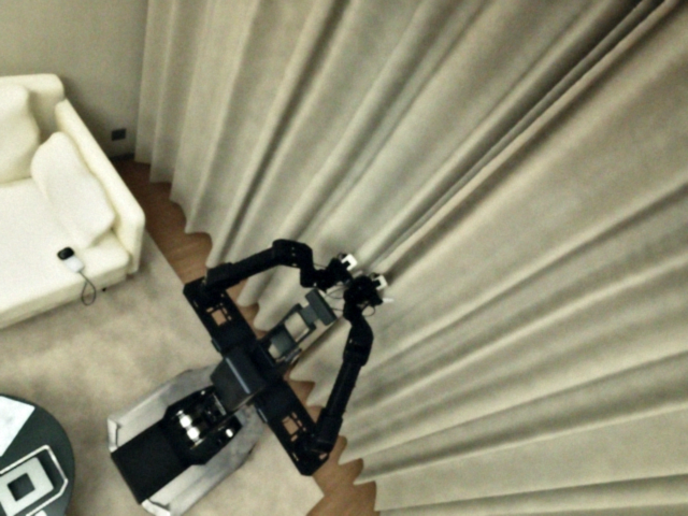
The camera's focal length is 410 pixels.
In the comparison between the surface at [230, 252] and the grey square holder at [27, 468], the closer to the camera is the grey square holder at [27, 468].
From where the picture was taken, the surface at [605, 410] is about 1.2 metres away.
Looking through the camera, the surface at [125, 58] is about 2.2 metres away.
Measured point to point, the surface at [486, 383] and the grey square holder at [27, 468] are 1.7 metres apart.
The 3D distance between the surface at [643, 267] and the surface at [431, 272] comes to 0.6 metres.
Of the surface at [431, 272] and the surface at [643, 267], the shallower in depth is the surface at [643, 267].
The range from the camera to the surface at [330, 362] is 2.3 metres.
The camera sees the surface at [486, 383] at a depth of 1.6 metres.
